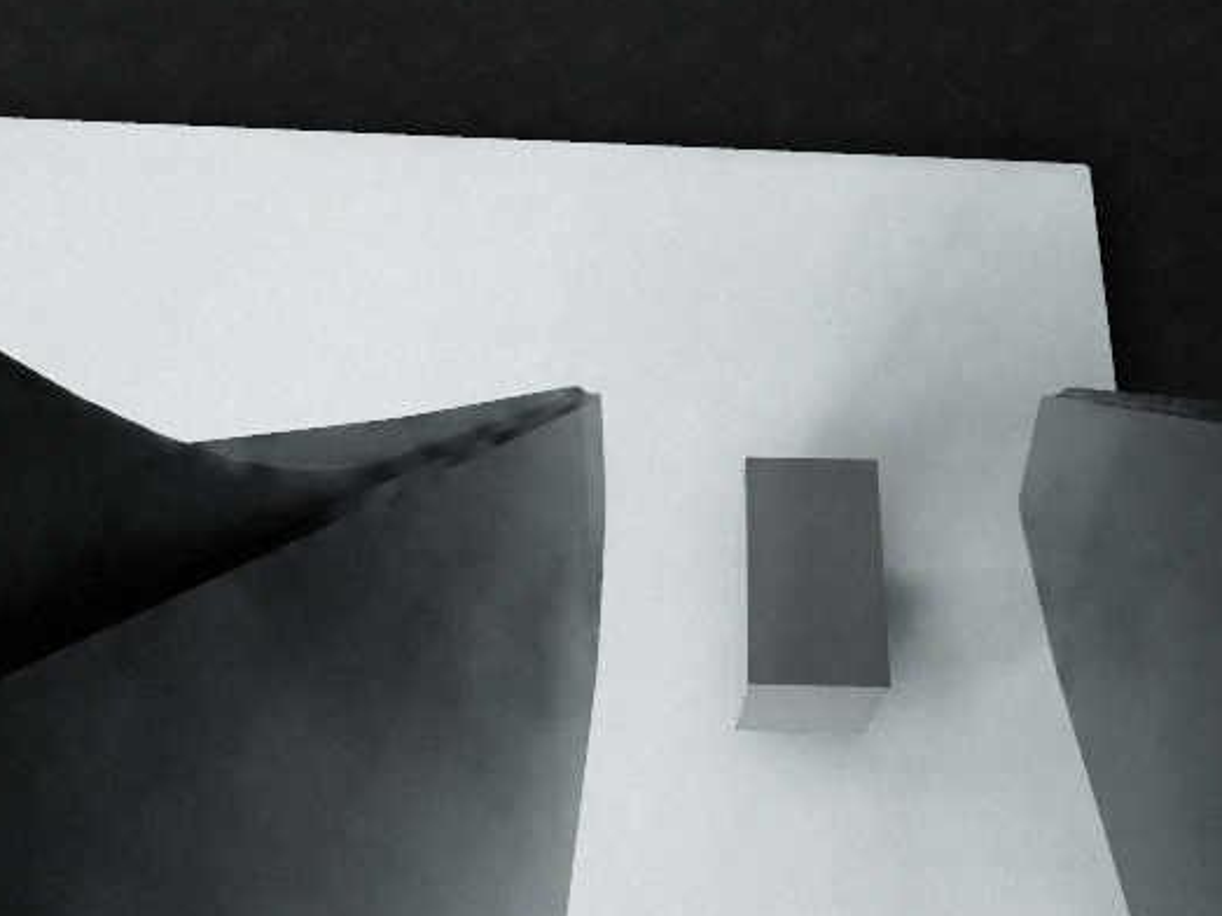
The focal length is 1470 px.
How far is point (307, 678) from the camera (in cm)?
3.1
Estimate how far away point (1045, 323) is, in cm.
17.4
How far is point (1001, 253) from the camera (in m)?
0.18
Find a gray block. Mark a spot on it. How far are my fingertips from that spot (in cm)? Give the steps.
Where the fingertips would meet: pixel (816, 443), depth ≈ 10.3 cm
Gray block: pixel (807, 667), depth ≈ 12.6 cm
Forward = object depth - fingertip depth = 12.6 - 10.3 = 2.3 cm
Right of the fingertips ≈ 0.1 cm
Down from the fingertips ≈ 2.2 cm
Distance = √(forward² + right² + down²) = √(2.3² + 0.1² + 2.2²) = 3.2 cm
